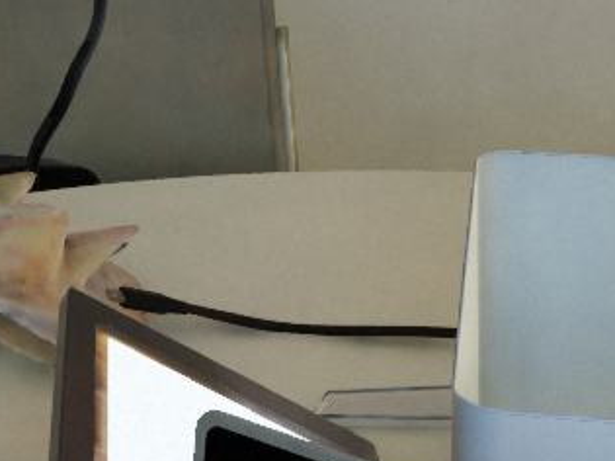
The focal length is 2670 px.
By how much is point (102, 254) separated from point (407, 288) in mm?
217

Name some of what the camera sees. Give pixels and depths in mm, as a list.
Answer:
- black cable (143, 297): 1641 mm

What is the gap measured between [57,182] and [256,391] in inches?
26.14

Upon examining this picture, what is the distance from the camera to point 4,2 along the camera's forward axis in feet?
7.260

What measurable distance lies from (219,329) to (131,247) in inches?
6.44

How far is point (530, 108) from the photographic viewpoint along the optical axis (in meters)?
3.104

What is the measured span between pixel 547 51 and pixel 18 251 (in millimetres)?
1550

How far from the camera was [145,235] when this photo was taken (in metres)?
1.834

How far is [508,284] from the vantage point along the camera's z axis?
4.944 feet

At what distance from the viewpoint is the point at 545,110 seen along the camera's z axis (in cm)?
310.4

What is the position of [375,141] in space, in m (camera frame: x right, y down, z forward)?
(0.080, -0.104, 3.119)

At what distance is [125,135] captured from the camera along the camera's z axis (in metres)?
2.252

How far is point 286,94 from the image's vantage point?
2.225 m

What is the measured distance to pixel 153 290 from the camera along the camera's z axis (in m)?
1.732

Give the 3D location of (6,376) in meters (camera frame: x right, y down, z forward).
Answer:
(-0.178, 0.086, 1.584)
